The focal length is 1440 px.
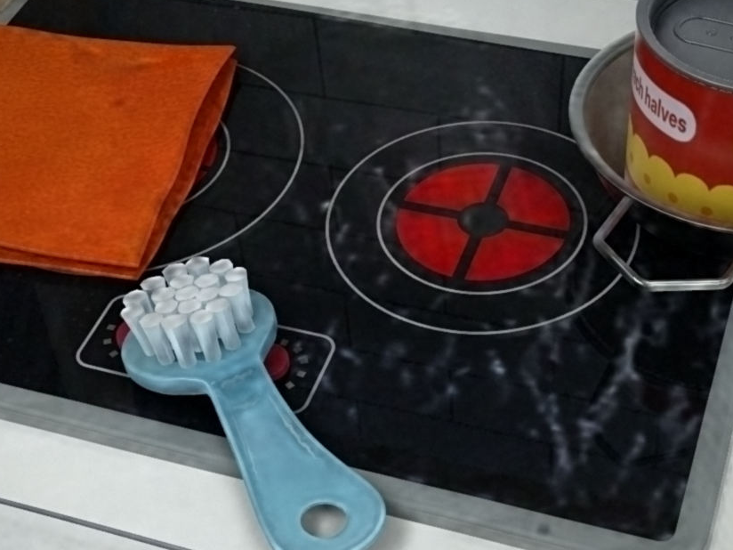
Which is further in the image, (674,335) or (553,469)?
(674,335)

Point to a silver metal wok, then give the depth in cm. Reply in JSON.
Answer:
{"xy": [595, 115], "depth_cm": 41.4}

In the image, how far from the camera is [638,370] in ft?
1.225

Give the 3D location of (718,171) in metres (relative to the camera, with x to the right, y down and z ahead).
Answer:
(0.091, -0.027, 0.371)

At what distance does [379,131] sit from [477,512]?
15.0 cm

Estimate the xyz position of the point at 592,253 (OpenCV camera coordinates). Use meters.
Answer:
(0.064, -0.006, 0.406)

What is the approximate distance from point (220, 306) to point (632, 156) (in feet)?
0.405

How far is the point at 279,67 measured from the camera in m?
0.480

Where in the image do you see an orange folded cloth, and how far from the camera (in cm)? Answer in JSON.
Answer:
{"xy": [112, 164], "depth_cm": 43.8}

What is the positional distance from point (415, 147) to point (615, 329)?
0.316 feet

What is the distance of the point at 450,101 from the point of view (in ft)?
1.511

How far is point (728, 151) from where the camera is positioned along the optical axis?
36.6cm

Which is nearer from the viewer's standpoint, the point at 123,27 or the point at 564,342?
the point at 564,342

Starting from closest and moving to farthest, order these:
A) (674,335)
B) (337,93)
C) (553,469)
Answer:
1. (553,469)
2. (674,335)
3. (337,93)

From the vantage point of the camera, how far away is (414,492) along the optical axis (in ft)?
1.147

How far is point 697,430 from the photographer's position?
0.358 meters

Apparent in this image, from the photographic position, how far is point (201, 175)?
0.442 m

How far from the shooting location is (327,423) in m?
0.368

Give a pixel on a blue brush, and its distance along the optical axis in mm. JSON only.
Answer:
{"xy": [196, 315], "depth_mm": 359}

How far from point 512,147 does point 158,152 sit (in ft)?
0.354
